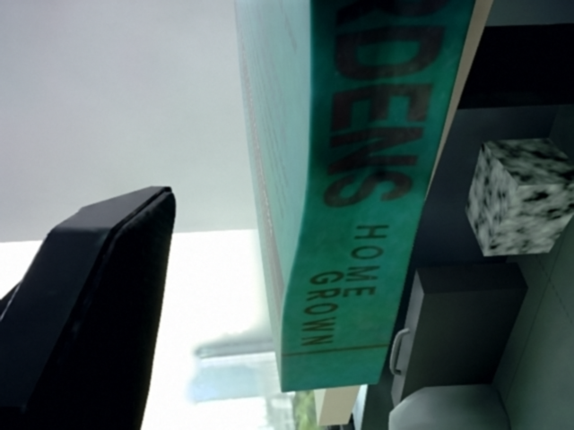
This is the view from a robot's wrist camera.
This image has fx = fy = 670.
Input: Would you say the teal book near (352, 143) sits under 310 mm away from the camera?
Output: Yes
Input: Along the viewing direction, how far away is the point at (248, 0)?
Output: Looks like 185 mm.
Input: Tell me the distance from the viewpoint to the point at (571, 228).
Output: Its depth is about 1637 mm.
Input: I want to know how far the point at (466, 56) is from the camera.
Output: 149 mm, roughly.
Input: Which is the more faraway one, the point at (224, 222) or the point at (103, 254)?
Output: That's the point at (224, 222).
